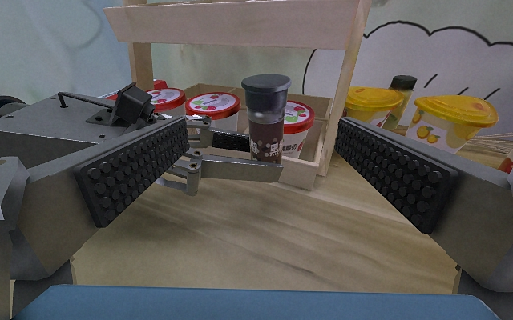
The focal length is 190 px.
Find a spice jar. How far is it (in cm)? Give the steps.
Position in the image: (263, 135)
Edges: (249, 135), (282, 135)
Apparent size = 282 − 249 = 33 px
Real size ≈ 3.3 cm
Distance from the camera = focal length × real size / apparent size = 190 × 3.3 / 33 = 19.0 cm
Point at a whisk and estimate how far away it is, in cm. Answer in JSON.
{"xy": [488, 141], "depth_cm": 35.0}
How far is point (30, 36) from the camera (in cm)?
39.8
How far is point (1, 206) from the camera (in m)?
0.025
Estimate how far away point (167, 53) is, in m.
0.600
